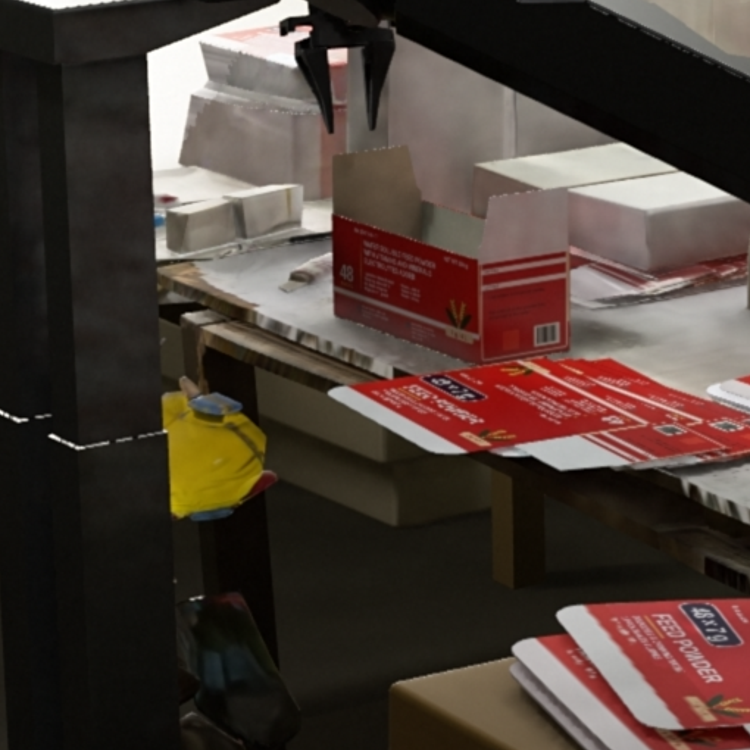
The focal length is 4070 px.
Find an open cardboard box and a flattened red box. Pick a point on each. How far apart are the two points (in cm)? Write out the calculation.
Open cardboard box: pixel (516, 259), depth ≈ 335.4 cm
Flattened red box: pixel (434, 406), depth ≈ 320.7 cm
Gap in the image plane ≈ 13.6 cm
Depth gap = 335.4 - 320.7 = 14.7 cm
Total distance = √(gap in the image plane² + depth gap²) = √(13.6² + 14.7²) = 20.0 cm
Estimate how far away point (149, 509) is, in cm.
300.1
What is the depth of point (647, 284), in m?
3.580
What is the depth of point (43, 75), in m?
2.918
